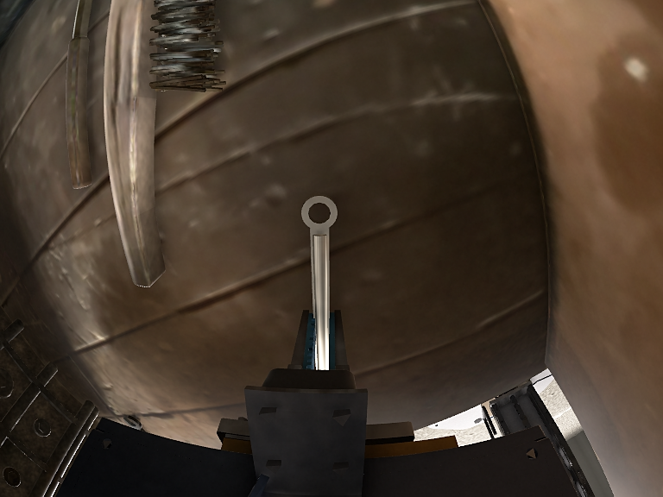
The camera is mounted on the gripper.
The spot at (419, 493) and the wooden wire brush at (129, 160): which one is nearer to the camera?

spot at (419, 493)

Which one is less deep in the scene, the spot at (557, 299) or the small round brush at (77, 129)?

small round brush at (77, 129)

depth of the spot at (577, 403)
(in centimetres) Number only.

15.9

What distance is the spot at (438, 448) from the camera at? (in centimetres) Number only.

7.2

